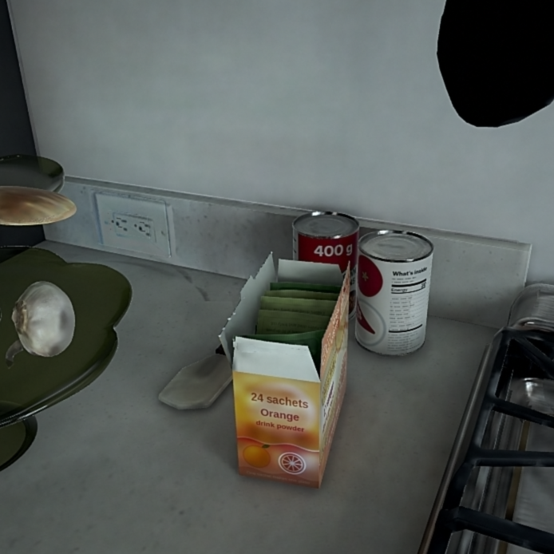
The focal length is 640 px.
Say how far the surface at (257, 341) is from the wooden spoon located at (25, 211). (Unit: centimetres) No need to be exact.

18 centimetres

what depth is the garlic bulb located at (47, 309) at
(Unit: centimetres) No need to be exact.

47 centimetres

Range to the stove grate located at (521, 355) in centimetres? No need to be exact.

62 centimetres

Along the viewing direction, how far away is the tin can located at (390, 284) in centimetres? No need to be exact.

63 centimetres

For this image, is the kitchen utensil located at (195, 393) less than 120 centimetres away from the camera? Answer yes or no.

Yes

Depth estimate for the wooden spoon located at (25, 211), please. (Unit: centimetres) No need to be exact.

39 centimetres

